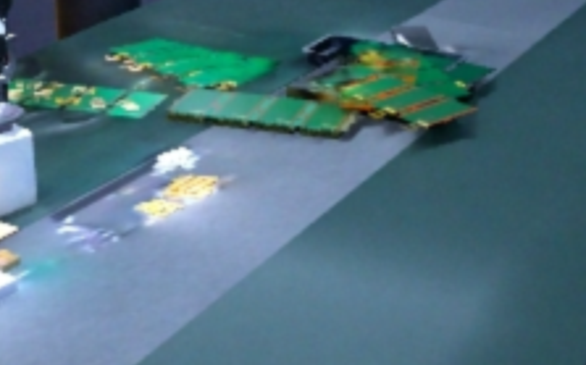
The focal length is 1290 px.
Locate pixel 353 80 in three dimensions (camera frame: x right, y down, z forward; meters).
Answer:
(0.070, -0.118, 1.490)

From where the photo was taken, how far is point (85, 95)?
1507 mm

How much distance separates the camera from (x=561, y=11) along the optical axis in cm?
185.5

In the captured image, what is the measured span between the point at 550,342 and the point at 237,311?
9.75 inches

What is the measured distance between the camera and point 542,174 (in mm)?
1298

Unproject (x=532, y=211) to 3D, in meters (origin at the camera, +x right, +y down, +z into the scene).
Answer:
(0.226, 0.027, 1.215)

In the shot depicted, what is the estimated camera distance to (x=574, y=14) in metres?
1.843

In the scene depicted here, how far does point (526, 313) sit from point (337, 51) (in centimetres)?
65.0

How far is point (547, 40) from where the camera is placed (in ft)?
5.654

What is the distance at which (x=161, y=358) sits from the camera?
97.2 centimetres

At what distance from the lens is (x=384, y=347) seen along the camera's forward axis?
98.5 cm

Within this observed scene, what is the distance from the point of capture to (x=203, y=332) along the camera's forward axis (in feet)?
3.306

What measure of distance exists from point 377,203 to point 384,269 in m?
0.137
